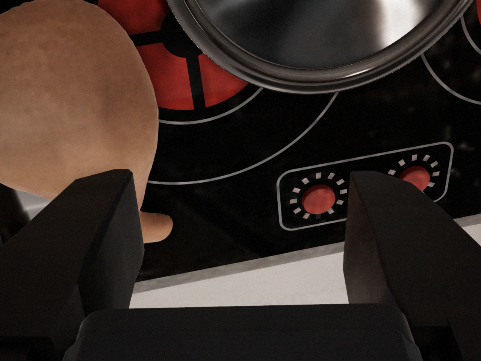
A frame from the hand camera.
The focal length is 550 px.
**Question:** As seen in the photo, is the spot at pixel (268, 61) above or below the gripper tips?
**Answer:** above

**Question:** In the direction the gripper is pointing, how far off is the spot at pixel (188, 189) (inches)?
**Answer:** 2.5 in

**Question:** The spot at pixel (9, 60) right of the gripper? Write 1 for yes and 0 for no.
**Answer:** 0

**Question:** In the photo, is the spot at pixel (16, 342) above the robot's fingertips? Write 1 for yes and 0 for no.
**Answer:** 0

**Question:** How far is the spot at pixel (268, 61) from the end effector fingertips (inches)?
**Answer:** 2.6 in

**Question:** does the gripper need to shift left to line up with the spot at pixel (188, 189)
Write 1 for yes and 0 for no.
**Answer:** 1

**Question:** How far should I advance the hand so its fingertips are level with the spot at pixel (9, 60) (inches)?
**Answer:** 0.8 in

